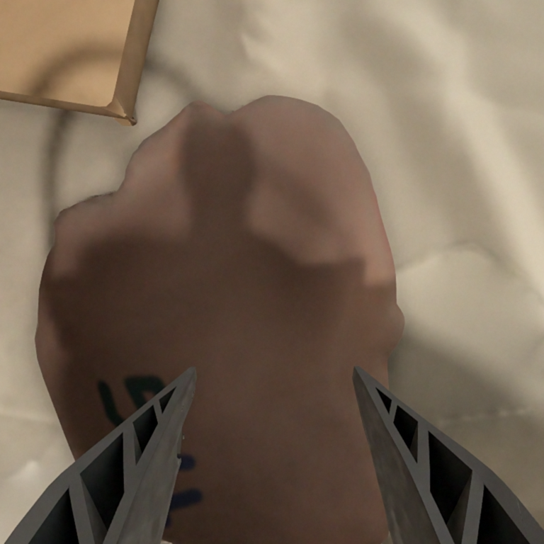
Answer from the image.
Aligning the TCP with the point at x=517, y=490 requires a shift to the right.
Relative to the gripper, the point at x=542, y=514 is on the right.
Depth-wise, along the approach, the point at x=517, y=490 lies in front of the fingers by 0.029 metres.
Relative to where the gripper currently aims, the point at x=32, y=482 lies 0.121 metres left and 0.107 metres down.
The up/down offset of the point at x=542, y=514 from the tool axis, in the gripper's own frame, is 0.123 metres down.
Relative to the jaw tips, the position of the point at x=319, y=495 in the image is lower.
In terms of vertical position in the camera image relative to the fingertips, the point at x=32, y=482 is further down.
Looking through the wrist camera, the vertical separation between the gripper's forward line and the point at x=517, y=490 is 0.113 metres down.
